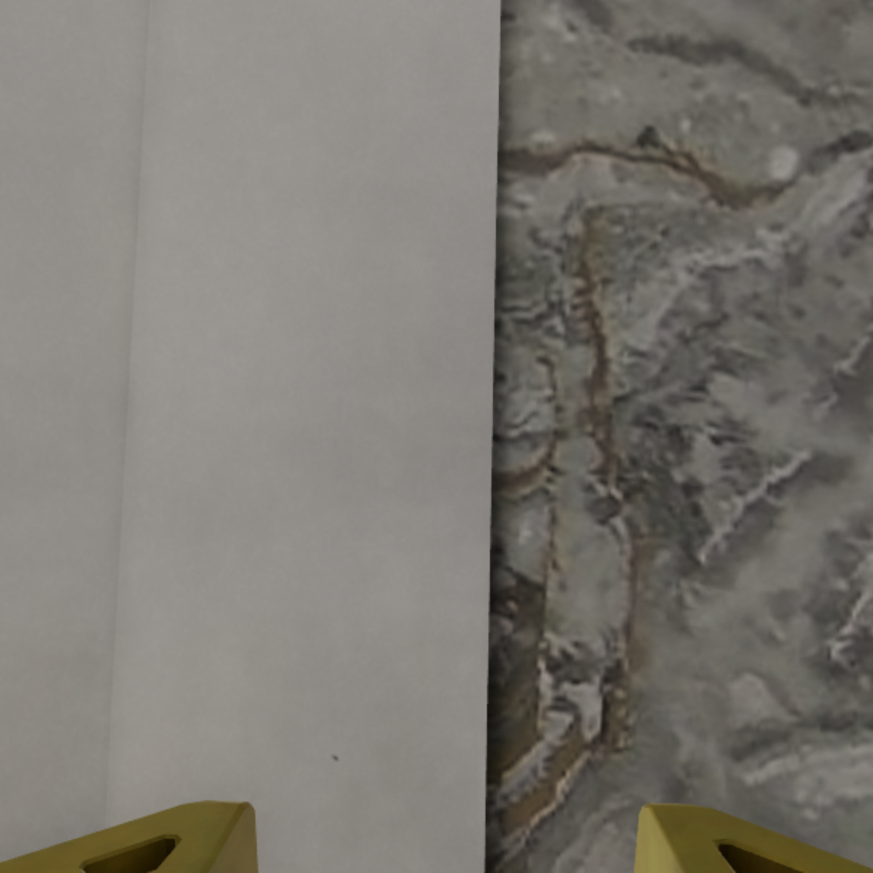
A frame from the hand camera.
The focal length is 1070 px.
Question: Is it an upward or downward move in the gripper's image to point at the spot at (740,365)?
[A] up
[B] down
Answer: [A]

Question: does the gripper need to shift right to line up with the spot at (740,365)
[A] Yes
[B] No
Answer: [A]

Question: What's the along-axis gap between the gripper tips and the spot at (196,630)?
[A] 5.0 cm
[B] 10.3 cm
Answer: [A]

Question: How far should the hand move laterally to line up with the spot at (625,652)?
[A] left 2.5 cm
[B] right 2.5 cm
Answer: [B]

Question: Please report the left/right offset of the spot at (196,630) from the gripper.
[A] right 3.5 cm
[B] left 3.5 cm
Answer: [B]

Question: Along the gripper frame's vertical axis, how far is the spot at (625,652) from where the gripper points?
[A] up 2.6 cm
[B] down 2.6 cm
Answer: [B]

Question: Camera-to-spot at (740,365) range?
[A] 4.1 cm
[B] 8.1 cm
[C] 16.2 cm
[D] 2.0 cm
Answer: [C]

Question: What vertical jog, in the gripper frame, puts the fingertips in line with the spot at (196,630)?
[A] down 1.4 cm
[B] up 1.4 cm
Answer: [A]

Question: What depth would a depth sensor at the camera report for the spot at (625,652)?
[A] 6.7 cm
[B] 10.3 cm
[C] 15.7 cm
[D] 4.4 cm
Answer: [C]

